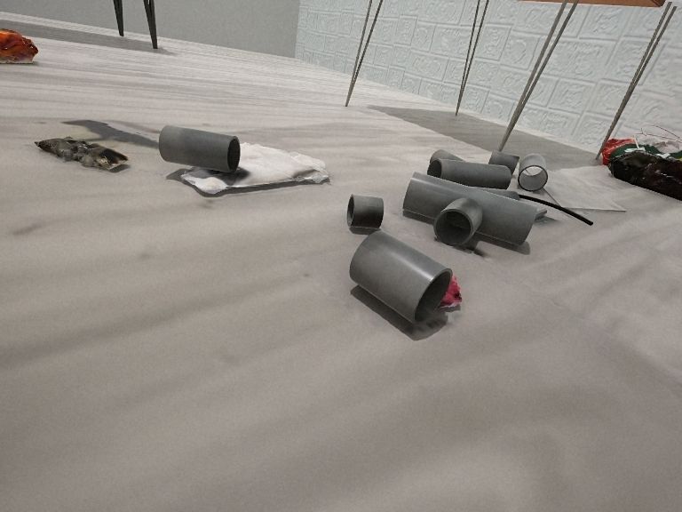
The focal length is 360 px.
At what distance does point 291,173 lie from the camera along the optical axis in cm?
33.3

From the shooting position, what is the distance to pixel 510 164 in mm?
493

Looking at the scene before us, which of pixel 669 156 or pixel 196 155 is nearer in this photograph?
pixel 196 155

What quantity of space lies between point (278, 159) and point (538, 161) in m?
0.335

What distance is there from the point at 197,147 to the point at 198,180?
2.5cm

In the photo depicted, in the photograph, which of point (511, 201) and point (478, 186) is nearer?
point (511, 201)

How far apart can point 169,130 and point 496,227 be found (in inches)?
10.70

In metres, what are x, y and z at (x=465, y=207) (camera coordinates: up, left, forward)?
(0.037, -0.094, 0.269)

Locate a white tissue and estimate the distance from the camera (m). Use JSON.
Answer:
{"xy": [289, 168], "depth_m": 0.336}

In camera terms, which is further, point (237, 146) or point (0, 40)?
point (0, 40)

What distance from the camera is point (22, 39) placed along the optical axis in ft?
1.888

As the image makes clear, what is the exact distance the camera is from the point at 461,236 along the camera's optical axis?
0.945ft

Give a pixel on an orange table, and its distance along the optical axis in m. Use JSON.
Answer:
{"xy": [522, 105], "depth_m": 0.521}

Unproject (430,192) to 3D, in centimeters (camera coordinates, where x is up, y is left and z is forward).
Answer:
(5.3, -7.4, 29.7)

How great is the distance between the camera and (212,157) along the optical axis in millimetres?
280

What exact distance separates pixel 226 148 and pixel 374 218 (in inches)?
5.01

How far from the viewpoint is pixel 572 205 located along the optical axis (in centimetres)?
42.3

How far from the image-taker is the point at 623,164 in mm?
613

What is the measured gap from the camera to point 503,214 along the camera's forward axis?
0.282 metres

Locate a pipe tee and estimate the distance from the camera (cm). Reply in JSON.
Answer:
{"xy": [459, 220], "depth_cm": 29.6}
